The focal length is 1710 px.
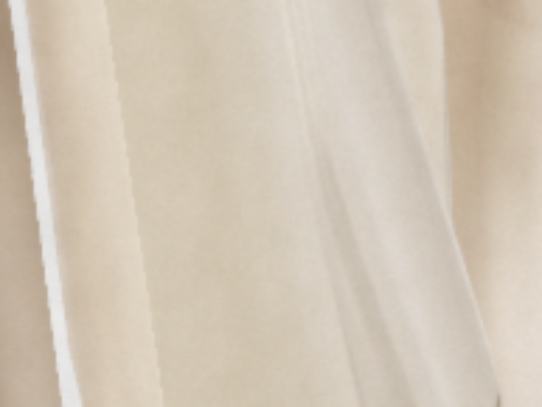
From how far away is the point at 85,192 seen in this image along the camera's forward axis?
83mm

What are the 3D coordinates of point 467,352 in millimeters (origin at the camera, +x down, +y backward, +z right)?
(19, -219, 25)

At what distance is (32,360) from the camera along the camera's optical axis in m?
0.832

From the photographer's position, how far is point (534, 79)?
61.4cm

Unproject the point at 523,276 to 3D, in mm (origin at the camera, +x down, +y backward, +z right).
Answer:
(28, -647, 97)

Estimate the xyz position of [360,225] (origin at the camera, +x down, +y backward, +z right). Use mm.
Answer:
(2, -139, 7)

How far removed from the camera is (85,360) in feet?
0.284

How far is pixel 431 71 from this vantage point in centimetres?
35.1

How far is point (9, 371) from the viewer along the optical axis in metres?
0.846

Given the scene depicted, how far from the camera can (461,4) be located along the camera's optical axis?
0.622 m

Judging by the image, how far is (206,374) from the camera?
8.6cm

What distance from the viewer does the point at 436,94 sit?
0.355m
